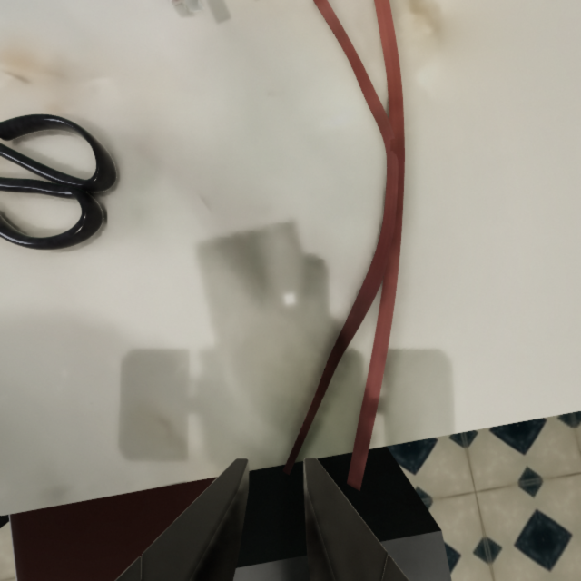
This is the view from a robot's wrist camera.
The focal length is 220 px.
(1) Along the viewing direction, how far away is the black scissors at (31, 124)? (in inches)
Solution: ~5.3 in
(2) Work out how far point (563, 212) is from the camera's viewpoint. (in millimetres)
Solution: ~140 mm
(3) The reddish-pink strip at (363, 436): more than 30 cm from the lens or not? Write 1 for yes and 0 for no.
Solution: 0
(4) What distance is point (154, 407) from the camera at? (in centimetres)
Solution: ~13.6 cm
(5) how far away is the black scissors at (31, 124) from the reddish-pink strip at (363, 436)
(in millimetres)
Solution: ~278 mm
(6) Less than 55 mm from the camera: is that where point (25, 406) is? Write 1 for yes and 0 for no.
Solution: 0
